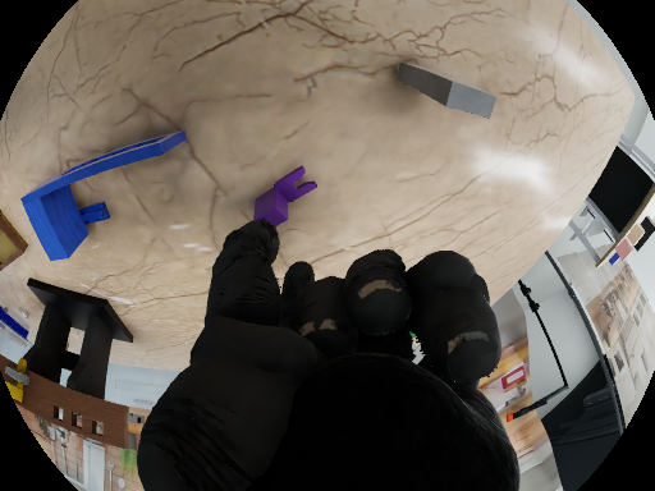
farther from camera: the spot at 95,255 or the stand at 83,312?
the stand at 83,312

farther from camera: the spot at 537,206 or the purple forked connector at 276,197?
the spot at 537,206

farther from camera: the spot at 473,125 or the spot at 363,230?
the spot at 363,230

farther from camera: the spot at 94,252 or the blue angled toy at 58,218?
the spot at 94,252

